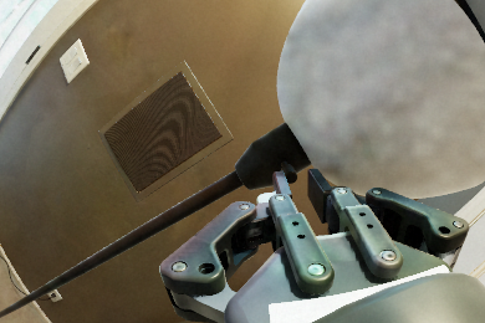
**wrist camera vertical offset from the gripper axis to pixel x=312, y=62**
Up 8.2 cm.

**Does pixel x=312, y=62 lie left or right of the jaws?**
Right.

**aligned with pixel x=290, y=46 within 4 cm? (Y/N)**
N.

